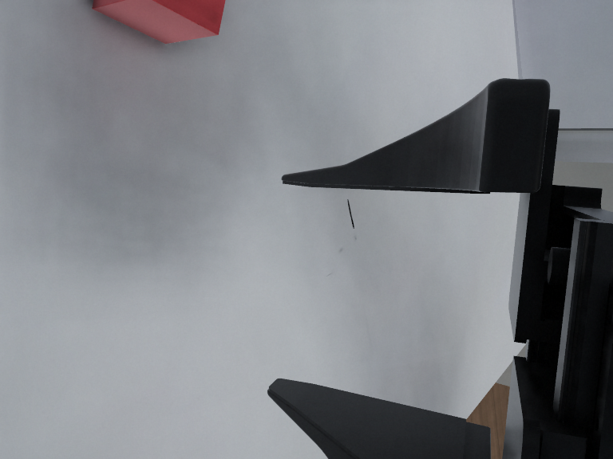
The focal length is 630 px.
Find the real distance, not the image one, between the spot at (29,246) and the spot at (499,171).
[A] 21 cm [B] 97 cm [C] 208 cm [D] 46 cm
Answer:
[A]
How far does the camera sit from the spot at (592,35)?
[A] 55 cm [B] 37 cm
Answer:
[A]
Is the distance from the camera to the spot at (586,52) smaller than the distance from the camera to the spot at (29,246)?
[A] Yes [B] No
Answer:
[B]
Which is further off, the spot at (499,171) or the spot at (128,122)?
[A] the spot at (128,122) [B] the spot at (499,171)
Answer:
[A]
depth from camera for the spot at (451,402)
[A] 104 cm [B] 56 cm
Answer:
[B]
Quick sanity check: the spot at (500,374) more than 200 cm out from the camera?
[A] No [B] Yes
Answer:
[A]
Roughly how far is the spot at (592,35) from the spot at (500,374) in the actual scene?
[A] 33 cm [B] 23 cm
Answer:
[A]
Could you work out the distance between the spot at (128,122) and the spot at (586,52)?
[A] 73 cm [B] 200 cm [C] 120 cm [D] 44 cm
Answer:
[D]
